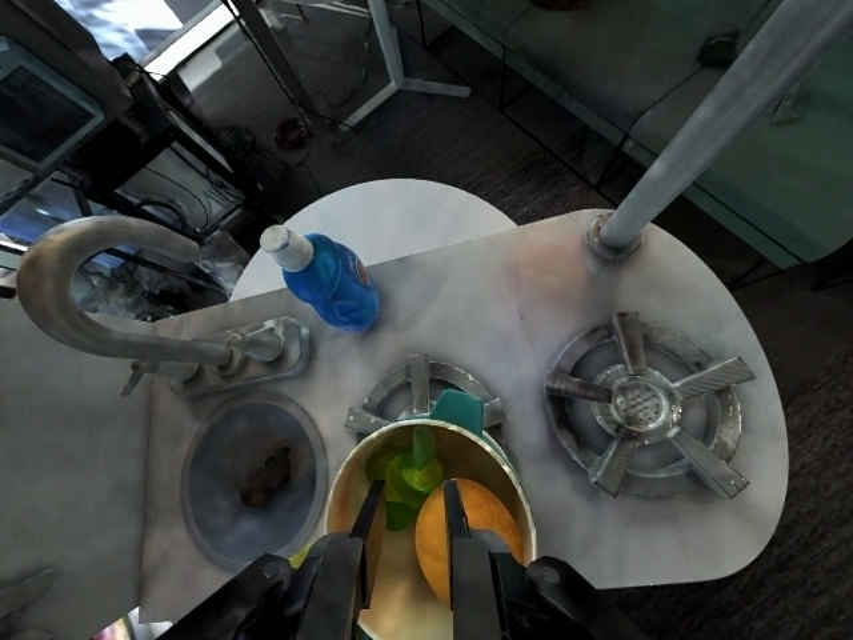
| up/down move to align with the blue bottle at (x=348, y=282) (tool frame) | Up by 11 cm. |
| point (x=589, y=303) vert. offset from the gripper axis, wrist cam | Up by 9 cm. |
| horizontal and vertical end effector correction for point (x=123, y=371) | Left by 32 cm; up by 2 cm. |
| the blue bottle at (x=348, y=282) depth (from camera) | 21 cm. |
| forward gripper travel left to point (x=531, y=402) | 12 cm. |
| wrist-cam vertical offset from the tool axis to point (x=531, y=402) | Up by 1 cm. |
